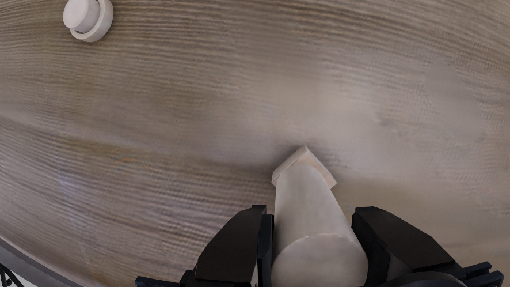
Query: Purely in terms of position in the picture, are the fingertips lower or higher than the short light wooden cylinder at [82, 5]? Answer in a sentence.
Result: The fingertips are lower in the picture.
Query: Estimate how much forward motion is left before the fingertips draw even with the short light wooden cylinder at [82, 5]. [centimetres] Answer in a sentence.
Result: Looking down the gripper's axis, the fingertips are behind the short light wooden cylinder at [82, 5] by 7.2 centimeters.
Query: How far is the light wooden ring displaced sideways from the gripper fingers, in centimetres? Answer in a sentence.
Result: I need to move sideways to line up with the light wooden ring, and the move is 15.6 centimeters left.
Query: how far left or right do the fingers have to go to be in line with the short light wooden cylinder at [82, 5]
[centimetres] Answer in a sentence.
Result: Compared with the fingertips, the short light wooden cylinder at [82, 5] sits off to the side by 16.6 centimeters left.
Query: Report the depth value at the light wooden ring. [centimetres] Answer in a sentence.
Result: Along the camera's viewing axis, the light wooden ring is 18.1 centimeters out.
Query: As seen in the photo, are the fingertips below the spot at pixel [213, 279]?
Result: No.
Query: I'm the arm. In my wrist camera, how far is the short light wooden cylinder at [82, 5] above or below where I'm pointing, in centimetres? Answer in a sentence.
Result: Measured in the wrist cam image, the short light wooden cylinder at [82, 5]'s vertical distance from the end effector's aim line is 12.7 centimeters up.
